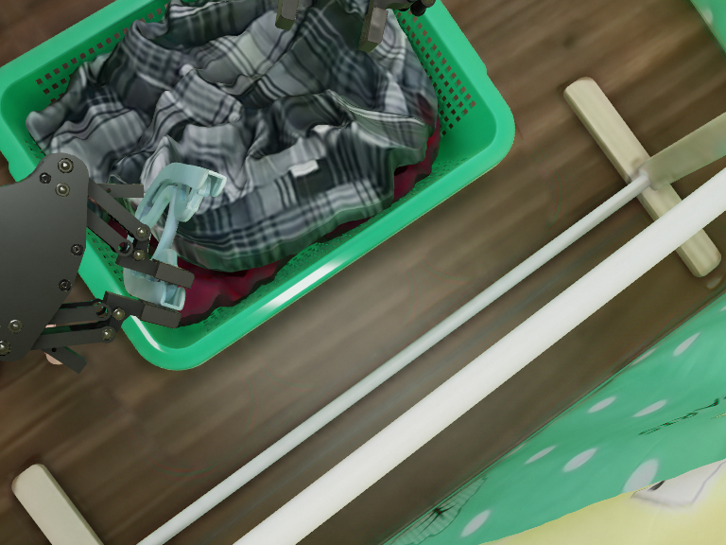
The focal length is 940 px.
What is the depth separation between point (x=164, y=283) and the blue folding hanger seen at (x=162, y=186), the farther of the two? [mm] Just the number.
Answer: 86
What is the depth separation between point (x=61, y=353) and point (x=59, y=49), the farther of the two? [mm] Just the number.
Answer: 316
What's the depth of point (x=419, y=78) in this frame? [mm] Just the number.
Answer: 786
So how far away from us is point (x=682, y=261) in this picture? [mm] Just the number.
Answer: 878
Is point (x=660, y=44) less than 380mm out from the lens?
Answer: Nope
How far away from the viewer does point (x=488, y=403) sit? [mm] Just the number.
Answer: 842
